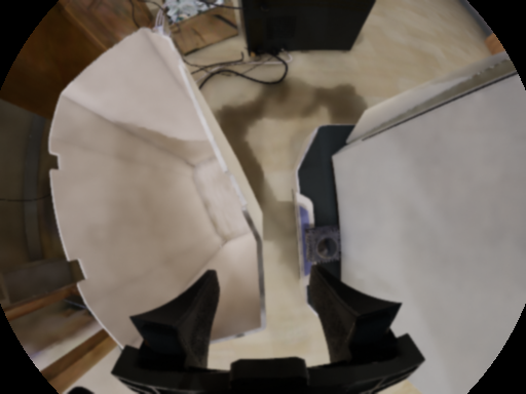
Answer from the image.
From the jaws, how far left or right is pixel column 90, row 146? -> Taken left-right from the claw, pixel column 90, row 146 is located 9.4 inches left.
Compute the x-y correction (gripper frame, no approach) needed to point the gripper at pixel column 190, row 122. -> For a straight-on approach to pixel column 190, row 122, shift the end effector 5.6 inches left and 5.7 inches up.
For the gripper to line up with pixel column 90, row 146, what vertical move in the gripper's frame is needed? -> Viewed through the wrist-mounted camera, pixel column 90, row 146 is displaced vertically from the gripper's boresight by 4.3 inches up.
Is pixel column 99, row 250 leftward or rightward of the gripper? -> In this image, pixel column 99, row 250 sits on the gripper's left.
